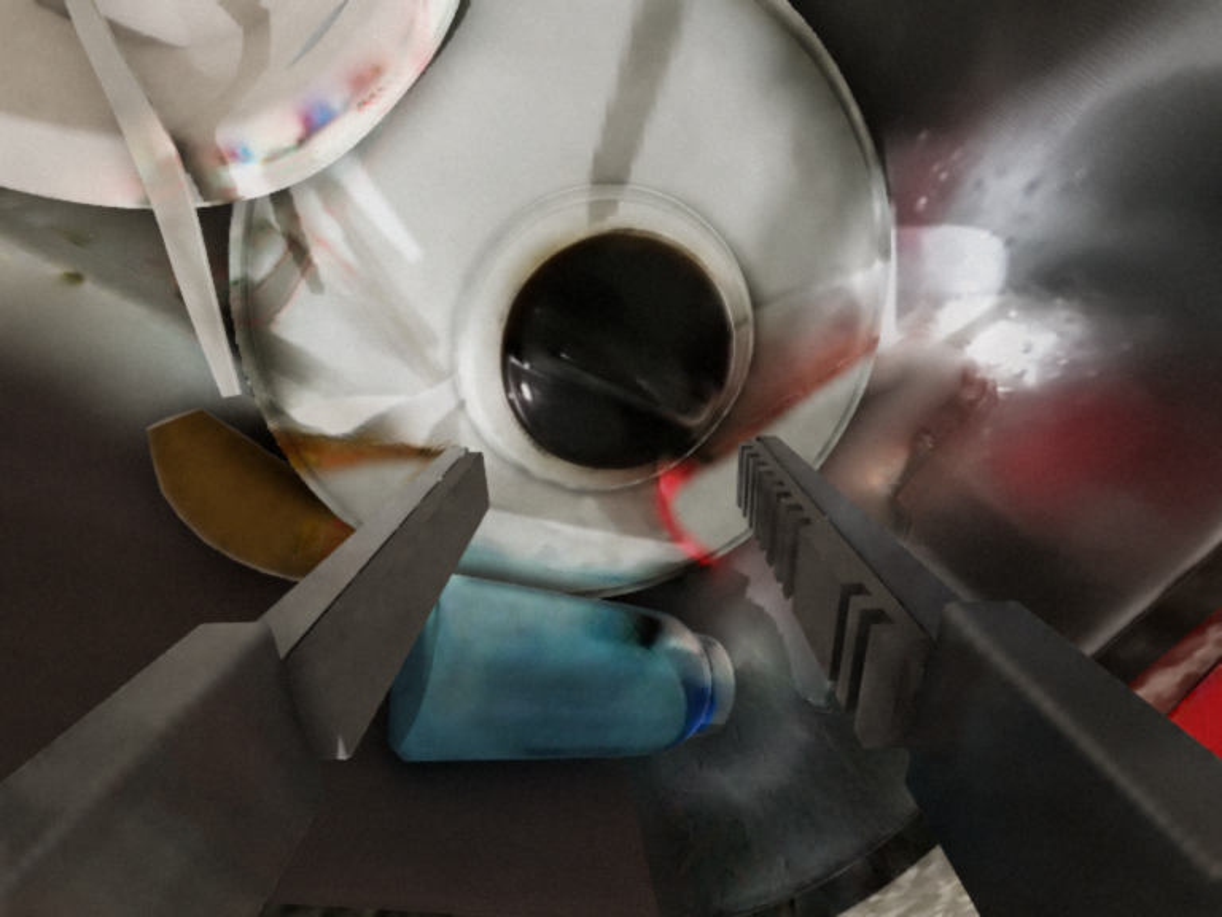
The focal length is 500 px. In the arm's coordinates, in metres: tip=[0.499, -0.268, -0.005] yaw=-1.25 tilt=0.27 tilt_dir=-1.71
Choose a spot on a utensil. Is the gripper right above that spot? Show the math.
Utensil: pixel (164, 198)
Where the gripper would land: (558, 369)
Error right in the image: about -0.085 m
Error up in the image: about 0.051 m
Image right, in the arm's axes = (cos(yaw), sin(yaw)) = (cos(-1.25), sin(-1.25)) = (0.315, -0.949)
Image up, in the arm's axes = (-sin(yaw), cos(yaw)) = (0.949, 0.315)
Move = error right * image right + error up * image up = -0.085 * (0.315, -0.949) + 0.051 * (0.949, 0.315) = (0.022, 0.097) m
Target = tip + move = (0.499, -0.268) + (0.022, 0.097) = (0.521, -0.171) m
Distance to move = sqrt(0.022^2 + 0.097^2) = 0.099 m
Lined up (within 0.02 m)? 0.099 >= 0.02, so no
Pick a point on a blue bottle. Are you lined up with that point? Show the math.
Blue bottle: pixel (600, 698)
Where the gripper would land: (558, 369)
Error right in the image: about 0.002 m
Error up in the image: about -0.125 m
Image right, in the arm's axes = (cos(yaw), sin(yaw)) = (cos(-1.25), sin(-1.25)) = (0.315, -0.949)
Image up, in the arm's axes = (-sin(yaw), cos(yaw)) = (0.949, 0.315)
Move = error right * image right + error up * image up = 0.002 * (0.315, -0.949) + (-0.125) * (0.949, 0.315) = (-0.118, -0.041) m
Target = tip + move = (0.499, -0.268) + (-0.118, -0.041) = (0.381, -0.309) m
Distance to move = sqrt((-0.118)^2 + (-0.041)^2) = 0.125 m
Lined up (within 0.02 m)? 0.125 >= 0.02, so no
